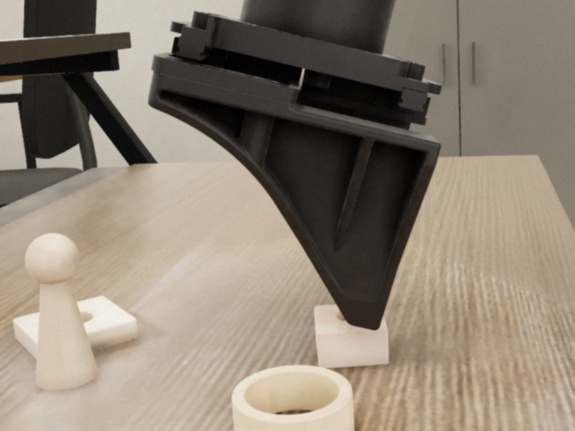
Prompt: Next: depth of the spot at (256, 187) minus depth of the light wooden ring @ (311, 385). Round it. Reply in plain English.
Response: The difference in camera distance, the spot at (256, 187) minus the light wooden ring @ (311, 385), is 38 centimetres.

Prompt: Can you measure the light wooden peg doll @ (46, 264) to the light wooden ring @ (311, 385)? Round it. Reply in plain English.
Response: The 3D distance between the light wooden peg doll @ (46, 264) and the light wooden ring @ (311, 385) comes to 11 centimetres.

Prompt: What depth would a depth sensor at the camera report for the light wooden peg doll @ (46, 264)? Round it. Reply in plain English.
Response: The depth of the light wooden peg doll @ (46, 264) is 30 centimetres.

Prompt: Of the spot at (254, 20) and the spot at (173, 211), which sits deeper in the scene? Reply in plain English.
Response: Out of the spot at (254, 20) and the spot at (173, 211), the one further from the camera is the spot at (173, 211).

